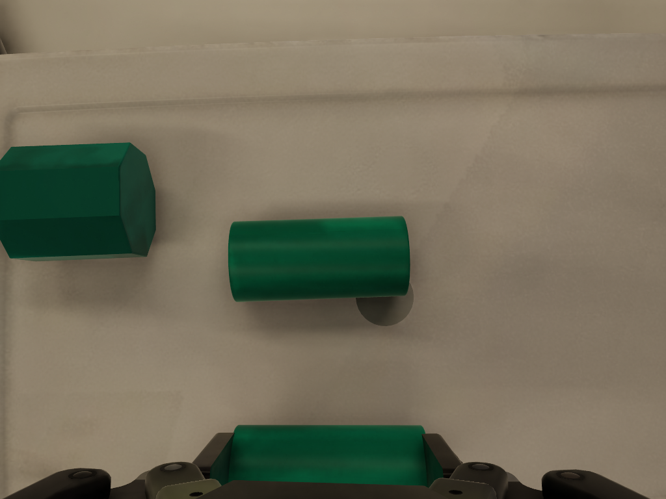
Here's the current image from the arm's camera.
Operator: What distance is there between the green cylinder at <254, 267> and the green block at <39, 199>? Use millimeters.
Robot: about 69 mm
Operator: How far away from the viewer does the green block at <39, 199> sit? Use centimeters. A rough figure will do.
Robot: about 17 cm
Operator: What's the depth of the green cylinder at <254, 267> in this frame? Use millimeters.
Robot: about 178 mm
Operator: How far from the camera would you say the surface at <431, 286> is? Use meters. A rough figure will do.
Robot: about 0.21 m
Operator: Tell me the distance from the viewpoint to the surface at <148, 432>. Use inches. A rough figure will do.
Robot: about 8 in
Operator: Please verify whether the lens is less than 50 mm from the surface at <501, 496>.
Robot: no
